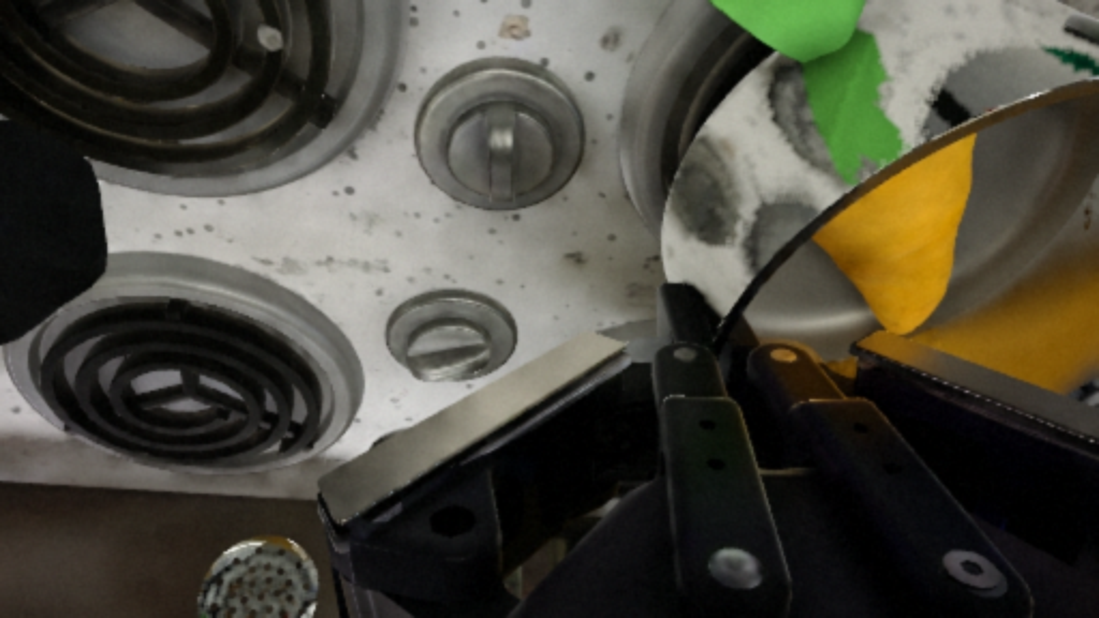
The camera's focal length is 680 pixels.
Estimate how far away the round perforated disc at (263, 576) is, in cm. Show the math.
Real size ≈ 4.4 cm
Opposite edges: (206, 576), (317, 576)
Size in pixels = 317 - 206 = 111 px
Depth = focal length · real size / size in pixels = 680 · 4.4 / 111 = 27.0 cm
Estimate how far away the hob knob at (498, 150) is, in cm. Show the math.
Real size ≈ 3.4 cm
Opposite edges: (463, 186), (538, 111)
Size in pixels = √((538 - 463)² + (186 - 111)²) = 106 px
Depth = focal length · real size / size in pixels = 680 · 3.4 / 106 = 21.8 cm
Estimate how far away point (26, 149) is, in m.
0.060
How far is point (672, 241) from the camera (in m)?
0.173
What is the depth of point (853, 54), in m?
0.137
